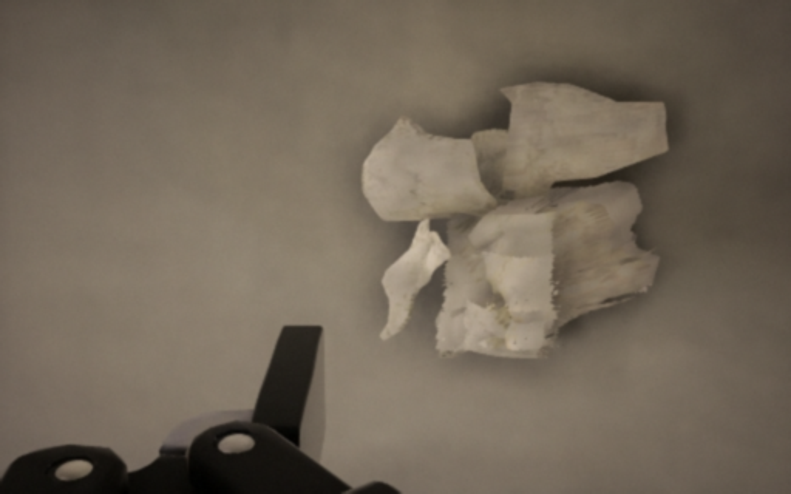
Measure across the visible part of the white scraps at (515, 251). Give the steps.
Real size ~ 5.9 cm
Edge pixels: (515, 86), (515, 357)
Apparent size = 357 - 86 = 271 px
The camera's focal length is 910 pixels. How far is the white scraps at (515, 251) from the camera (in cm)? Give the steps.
Distance from the camera = focal length * real size / apparent size = 910 * 5.9 / 271 = 19.8 cm
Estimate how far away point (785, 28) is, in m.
0.198
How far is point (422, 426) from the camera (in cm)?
24.4
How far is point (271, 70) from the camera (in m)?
0.204
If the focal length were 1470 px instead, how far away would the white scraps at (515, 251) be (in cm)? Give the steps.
Distance from the camera = focal length * real size / apparent size = 1470 * 5.9 / 271 = 32.0 cm
